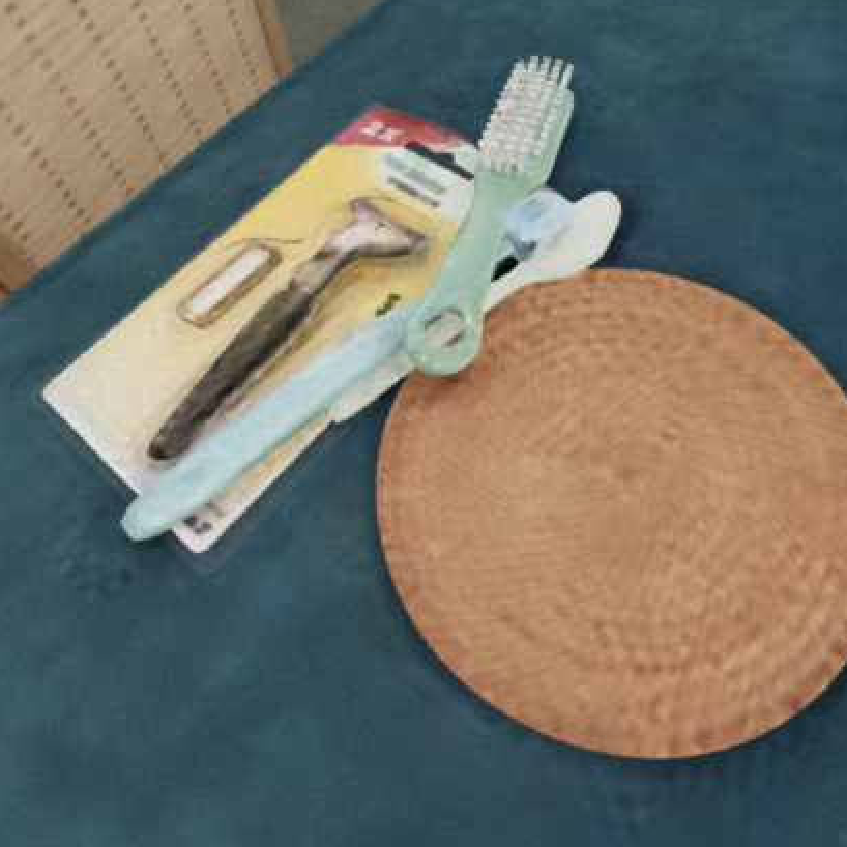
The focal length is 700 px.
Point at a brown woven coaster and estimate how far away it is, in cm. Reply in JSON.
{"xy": [661, 458], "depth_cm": 22.3}
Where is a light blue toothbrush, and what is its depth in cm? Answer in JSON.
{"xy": [220, 466], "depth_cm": 21.8}
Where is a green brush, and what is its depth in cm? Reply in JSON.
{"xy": [477, 245], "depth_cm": 25.4}
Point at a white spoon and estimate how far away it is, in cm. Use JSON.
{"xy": [576, 253], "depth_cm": 26.9}
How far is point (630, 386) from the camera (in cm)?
23.7
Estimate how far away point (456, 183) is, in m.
0.292
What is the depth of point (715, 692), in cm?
18.8
